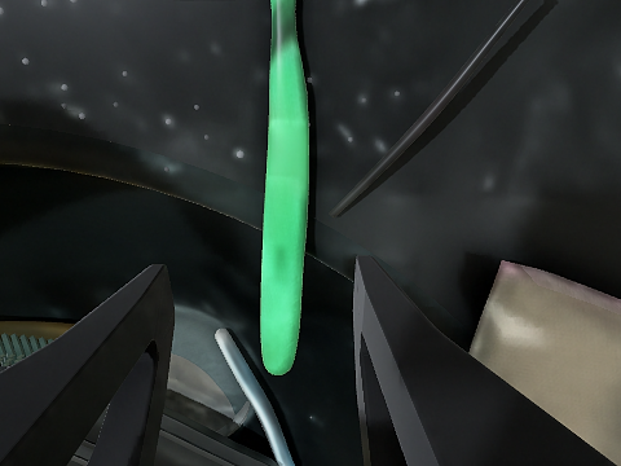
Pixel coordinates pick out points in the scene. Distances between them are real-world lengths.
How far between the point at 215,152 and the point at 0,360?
26.6cm

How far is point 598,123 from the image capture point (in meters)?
0.195

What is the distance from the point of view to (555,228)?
0.677 feet

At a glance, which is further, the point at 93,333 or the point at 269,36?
the point at 269,36

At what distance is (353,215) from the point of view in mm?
205

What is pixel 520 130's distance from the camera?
19.5 cm

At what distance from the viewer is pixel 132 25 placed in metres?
0.184

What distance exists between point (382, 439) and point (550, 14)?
0.480 ft

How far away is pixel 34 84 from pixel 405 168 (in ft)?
0.403

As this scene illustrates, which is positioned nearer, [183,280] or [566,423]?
[566,423]

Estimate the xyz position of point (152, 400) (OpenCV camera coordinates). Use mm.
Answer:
(-28, 29, 104)

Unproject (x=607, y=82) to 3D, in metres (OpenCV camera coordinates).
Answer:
(0.094, -0.048, 0.190)

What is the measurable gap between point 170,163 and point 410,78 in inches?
3.27

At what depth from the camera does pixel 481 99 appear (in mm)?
192

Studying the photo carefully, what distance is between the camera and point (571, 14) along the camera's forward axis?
18.4cm

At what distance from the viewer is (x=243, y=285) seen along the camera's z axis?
389 millimetres

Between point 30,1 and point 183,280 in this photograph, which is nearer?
point 30,1
